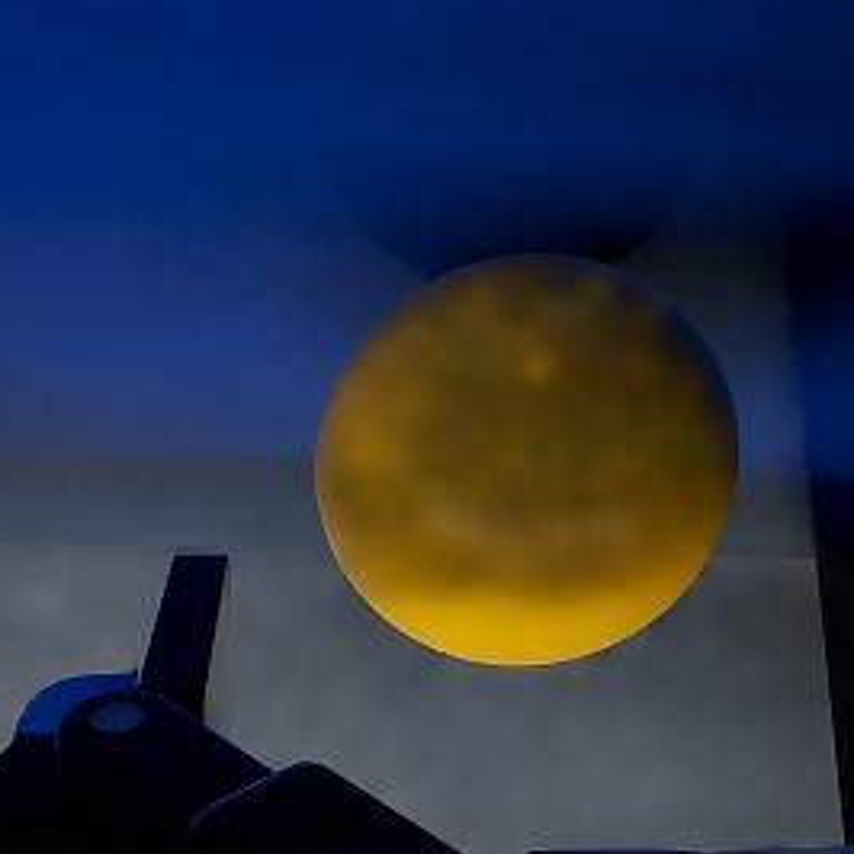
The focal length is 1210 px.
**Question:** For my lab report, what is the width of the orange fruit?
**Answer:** Approximately 5.7 cm.

